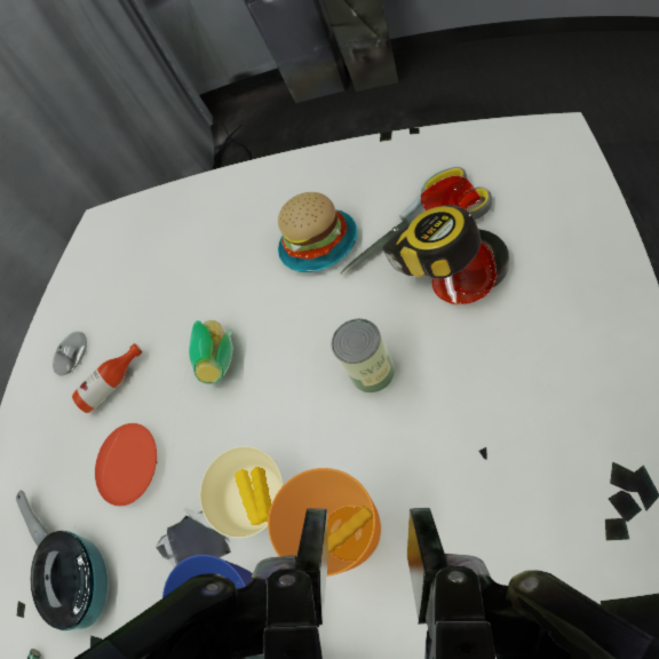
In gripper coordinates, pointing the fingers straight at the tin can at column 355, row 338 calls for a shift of 3mm left and 34mm up.
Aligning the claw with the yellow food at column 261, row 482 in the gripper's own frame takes 85mm left and 92mm down.
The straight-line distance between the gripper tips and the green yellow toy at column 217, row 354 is 338mm.
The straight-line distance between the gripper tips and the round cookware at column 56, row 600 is 420mm.
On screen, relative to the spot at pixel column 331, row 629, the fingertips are higher.
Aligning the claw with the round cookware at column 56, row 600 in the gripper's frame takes 310mm left and 231mm down.
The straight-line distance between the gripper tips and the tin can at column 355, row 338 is 245mm.
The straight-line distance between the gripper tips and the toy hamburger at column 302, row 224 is 385mm.
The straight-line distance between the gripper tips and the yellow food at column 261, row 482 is 255mm.
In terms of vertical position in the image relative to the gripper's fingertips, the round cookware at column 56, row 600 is further down.
